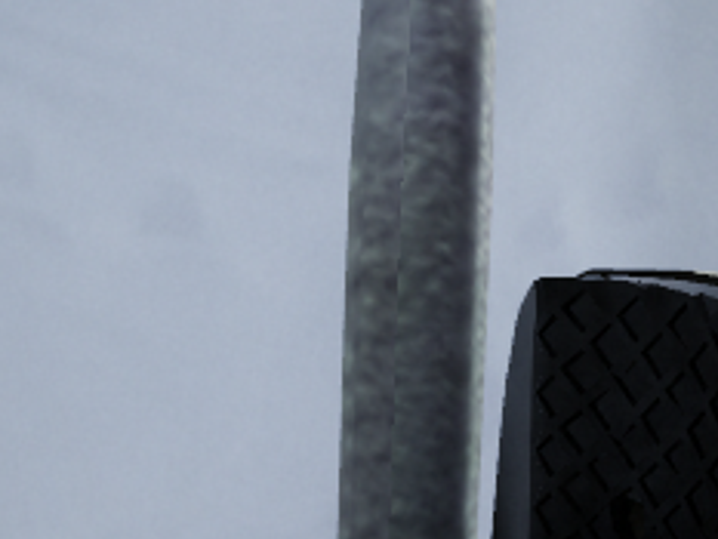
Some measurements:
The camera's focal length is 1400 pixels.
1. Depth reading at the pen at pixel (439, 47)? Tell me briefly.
Maybe 3.7 inches.
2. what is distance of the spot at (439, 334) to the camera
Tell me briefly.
The spot at (439, 334) sits about 3.6 inches away.
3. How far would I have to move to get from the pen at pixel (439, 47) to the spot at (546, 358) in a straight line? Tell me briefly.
I'd say 1.2 inches.
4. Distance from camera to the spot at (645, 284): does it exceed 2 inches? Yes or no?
Yes.
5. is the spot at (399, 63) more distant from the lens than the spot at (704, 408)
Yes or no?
Yes.
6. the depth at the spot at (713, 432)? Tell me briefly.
That's 2.4 inches.
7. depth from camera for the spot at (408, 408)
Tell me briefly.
Roughly 3.6 inches from the viewpoint.
